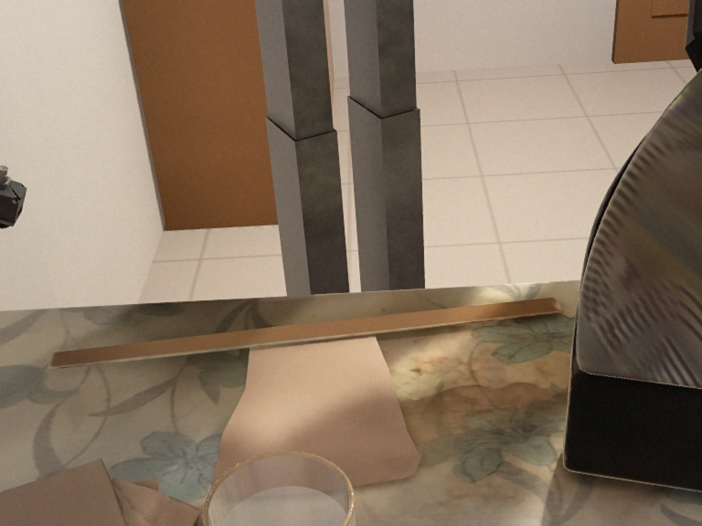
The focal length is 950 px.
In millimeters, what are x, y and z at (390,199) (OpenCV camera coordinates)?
(42, -67, 994)

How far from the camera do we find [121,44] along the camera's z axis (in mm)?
2355

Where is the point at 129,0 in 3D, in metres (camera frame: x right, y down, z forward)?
(-0.549, -0.651, 2.345)

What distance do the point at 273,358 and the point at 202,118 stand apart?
70.44 inches

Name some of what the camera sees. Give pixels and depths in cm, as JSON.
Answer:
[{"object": "long brown strip", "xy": [292, 337], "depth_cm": 83.1}]

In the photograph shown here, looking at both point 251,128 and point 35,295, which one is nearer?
point 35,295

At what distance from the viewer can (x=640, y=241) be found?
1.880 feet

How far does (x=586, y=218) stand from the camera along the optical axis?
259.5 cm

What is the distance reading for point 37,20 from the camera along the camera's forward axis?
1.771 metres

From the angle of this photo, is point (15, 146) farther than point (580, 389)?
Yes

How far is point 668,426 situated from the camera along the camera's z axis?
624 mm

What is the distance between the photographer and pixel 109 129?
7.248ft

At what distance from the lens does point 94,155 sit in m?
2.084

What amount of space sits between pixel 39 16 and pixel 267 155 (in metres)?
0.876

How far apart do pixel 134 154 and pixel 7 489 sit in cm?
182.1

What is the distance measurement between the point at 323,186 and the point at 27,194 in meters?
0.911

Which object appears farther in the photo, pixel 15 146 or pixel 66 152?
pixel 66 152

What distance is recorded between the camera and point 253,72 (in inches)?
96.14
